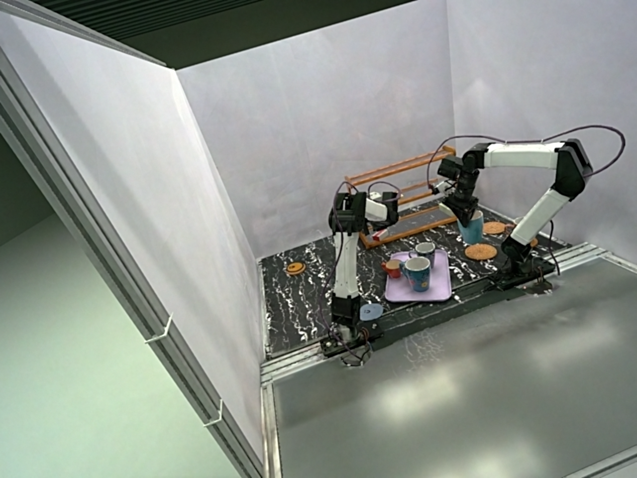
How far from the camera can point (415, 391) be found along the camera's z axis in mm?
812

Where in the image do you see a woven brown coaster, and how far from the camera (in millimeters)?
(485, 249), 1231 millimeters

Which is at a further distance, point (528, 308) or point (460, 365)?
point (528, 308)

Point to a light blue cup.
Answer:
[476, 231]

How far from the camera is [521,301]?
97.2 cm

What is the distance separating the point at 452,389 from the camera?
791 millimetres

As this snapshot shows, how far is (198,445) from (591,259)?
1.945m

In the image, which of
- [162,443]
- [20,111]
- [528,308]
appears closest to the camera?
[20,111]

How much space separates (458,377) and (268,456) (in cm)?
51.4

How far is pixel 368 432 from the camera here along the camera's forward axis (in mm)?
752

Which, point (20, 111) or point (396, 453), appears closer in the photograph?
point (20, 111)

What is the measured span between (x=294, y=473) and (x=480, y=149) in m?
0.974

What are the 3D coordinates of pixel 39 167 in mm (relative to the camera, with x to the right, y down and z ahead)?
(-340, -88, 388)

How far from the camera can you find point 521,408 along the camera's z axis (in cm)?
71.0

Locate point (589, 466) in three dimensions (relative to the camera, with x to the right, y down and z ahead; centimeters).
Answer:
(50.6, 42.4, 59.5)

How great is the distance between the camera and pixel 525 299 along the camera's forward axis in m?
0.975

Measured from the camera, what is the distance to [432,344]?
0.921m

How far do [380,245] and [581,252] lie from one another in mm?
723

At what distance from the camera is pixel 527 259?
39.78 inches
